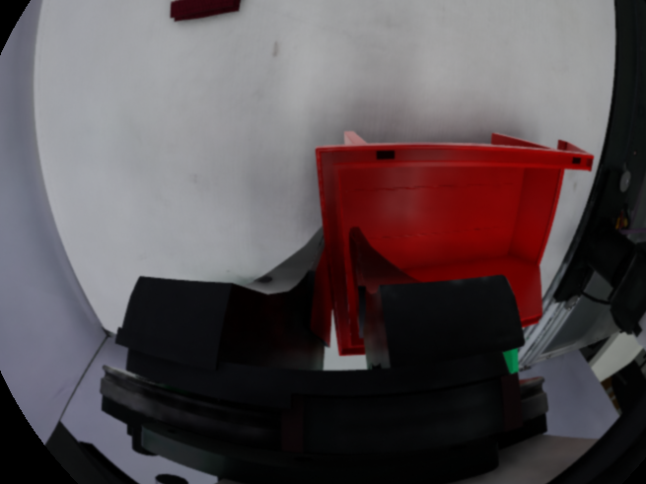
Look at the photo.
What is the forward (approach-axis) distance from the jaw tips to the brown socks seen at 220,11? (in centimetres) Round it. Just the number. 13
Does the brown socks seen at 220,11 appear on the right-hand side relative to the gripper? Nope
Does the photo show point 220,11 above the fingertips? Yep
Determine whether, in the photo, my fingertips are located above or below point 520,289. Above
